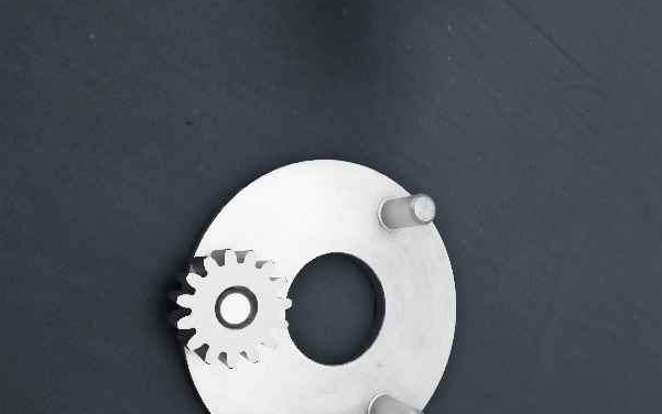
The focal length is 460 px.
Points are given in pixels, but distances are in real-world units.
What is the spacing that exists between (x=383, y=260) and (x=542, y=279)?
0.388ft

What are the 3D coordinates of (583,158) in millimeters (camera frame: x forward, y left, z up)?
(308, -165, 32)

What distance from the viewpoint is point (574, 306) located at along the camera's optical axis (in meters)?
0.289

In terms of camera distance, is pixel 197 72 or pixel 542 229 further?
pixel 542 229

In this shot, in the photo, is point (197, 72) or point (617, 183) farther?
point (617, 183)

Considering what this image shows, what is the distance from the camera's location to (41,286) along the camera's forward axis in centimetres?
16.7

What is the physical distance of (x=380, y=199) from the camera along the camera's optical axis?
0.225 meters

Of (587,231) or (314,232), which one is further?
(587,231)

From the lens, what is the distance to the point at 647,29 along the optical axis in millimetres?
355

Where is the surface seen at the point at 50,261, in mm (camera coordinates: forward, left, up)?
(169, 104, -20)

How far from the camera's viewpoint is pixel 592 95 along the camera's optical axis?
318 mm

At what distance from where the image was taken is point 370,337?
0.221 m

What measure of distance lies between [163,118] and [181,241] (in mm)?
52

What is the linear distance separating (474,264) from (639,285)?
0.148 m

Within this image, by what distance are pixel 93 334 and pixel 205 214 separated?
0.206 ft

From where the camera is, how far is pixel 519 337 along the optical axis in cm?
26.6

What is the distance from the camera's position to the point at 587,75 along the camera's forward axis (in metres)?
0.318
